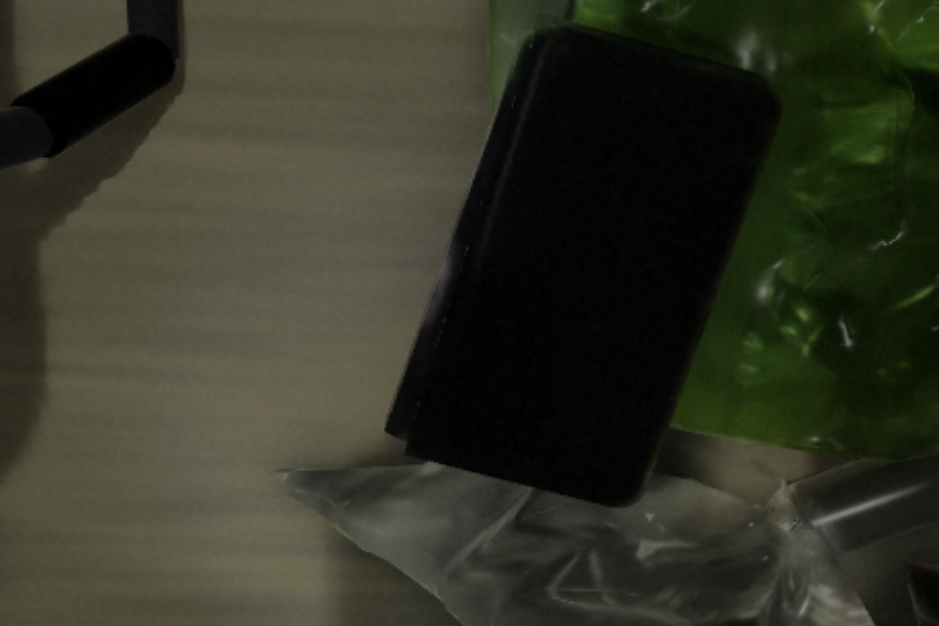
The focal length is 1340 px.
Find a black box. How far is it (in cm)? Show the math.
Pixel: (561, 334)
Edges: (508, 480), (661, 47)
Size in the image = √((661 - 508)² + (480 - 47)²) = 459 px
Real size ≈ 15.3 cm
Distance = focal length × real size / size in the image = 1340 × 15.3 / 459 = 44.7 cm
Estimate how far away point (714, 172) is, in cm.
41.5
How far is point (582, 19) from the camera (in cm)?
42.0
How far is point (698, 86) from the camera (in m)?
0.404
